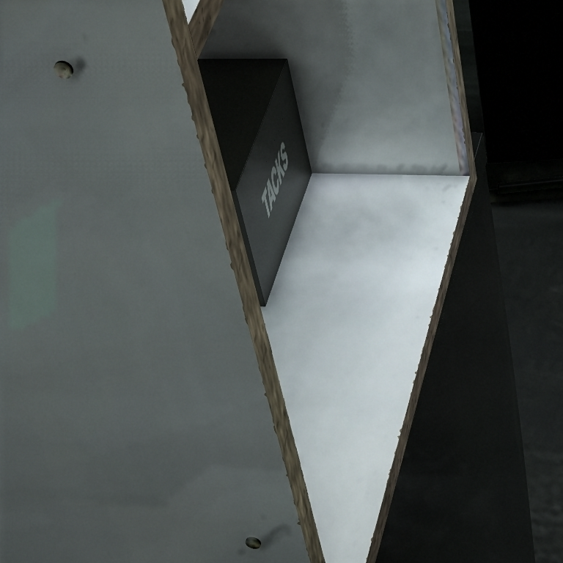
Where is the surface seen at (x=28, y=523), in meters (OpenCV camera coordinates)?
(-0.097, 0.093, 0.668)

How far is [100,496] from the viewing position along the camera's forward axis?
25.37 inches

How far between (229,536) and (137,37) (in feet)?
0.741

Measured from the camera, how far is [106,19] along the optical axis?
1.591 feet

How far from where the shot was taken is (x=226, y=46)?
0.868 metres

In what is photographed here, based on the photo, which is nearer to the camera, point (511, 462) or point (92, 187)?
point (92, 187)

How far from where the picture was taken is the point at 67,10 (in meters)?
0.486

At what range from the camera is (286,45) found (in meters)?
0.859

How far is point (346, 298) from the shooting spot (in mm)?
838

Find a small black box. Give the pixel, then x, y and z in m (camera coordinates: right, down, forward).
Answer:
[269,218], at (-0.006, -0.030, 0.845)

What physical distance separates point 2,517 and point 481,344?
0.369 m

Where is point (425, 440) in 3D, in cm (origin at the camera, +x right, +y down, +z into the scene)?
(7.0, 7.7, 84.7)

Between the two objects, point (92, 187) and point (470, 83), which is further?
point (470, 83)

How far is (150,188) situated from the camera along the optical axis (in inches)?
20.73

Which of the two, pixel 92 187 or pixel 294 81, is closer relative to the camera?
pixel 92 187

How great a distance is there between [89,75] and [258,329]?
0.111m

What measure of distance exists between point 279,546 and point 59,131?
19.6 centimetres

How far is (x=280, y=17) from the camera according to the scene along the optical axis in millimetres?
847
